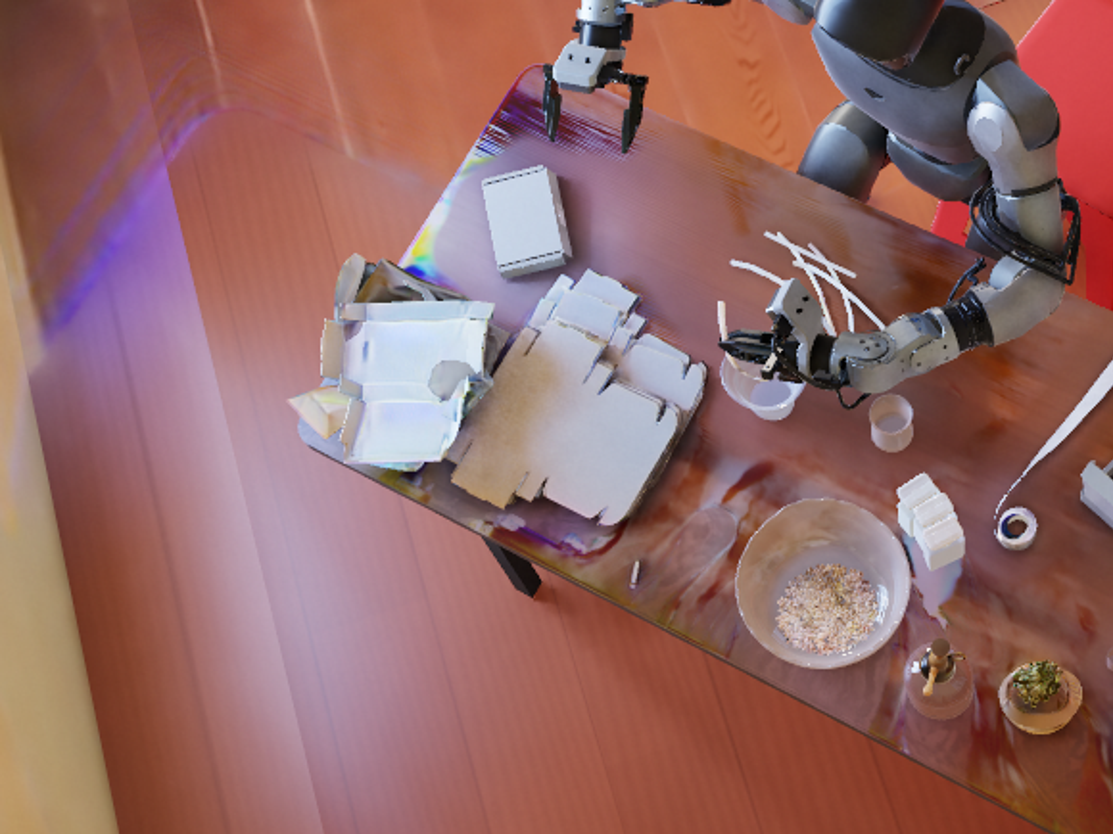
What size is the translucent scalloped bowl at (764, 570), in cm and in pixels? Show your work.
Real span: about 19.4 cm
Edge pixels: (762, 645), (884, 523)
Span in the image = sqrt((884 - 762)^2 + (645 - 523)^2) = 173 px
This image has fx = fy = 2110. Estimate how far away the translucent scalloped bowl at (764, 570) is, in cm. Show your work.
Depth = focal length * real span / span in the image = 2110 * 19.4 / 173 = 236.6 cm
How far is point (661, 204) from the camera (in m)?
2.62
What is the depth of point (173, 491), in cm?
337.2
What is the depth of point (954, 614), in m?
2.38
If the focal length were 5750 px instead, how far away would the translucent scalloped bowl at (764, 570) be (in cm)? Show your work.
Depth = focal length * real span / span in the image = 5750 * 19.4 / 173 = 644.8 cm
